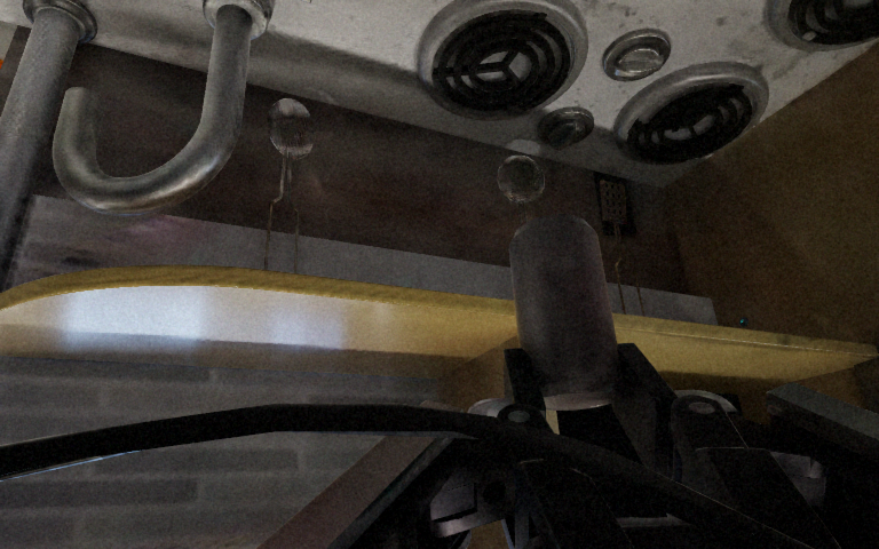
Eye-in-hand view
What lateral offset do the fingertips have to make up to be aligned with the stove knob seen at x=631, y=58?
Options: left: 11 cm | right: 11 cm
right: 11 cm
How far is the faucet seen at x=191, y=172 laterally from where the fingertips are?
Options: right: 16 cm | left: 16 cm
left: 16 cm
Which way is the hanging spatula seen at x=607, y=217, left or right of the gripper jaws?
Options: right | left
right
